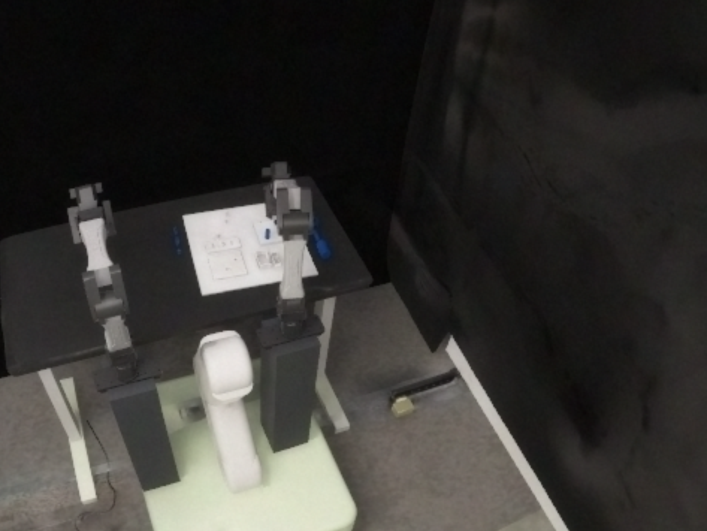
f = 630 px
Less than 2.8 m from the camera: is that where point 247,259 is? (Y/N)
Y.
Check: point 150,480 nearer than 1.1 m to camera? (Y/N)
N.
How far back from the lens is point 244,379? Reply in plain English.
In this image, the depth of point 244,379 is roughly 1.78 m.
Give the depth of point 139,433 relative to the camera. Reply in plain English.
The z-distance from the camera to point 139,433 is 1.79 m.
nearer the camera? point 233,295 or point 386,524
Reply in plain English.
Depth-wise, of point 233,295 and point 386,524, the nearer is point 233,295.
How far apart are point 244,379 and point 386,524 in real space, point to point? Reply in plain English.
A straight line from point 244,379 to point 386,524 would be 1.07 m long.
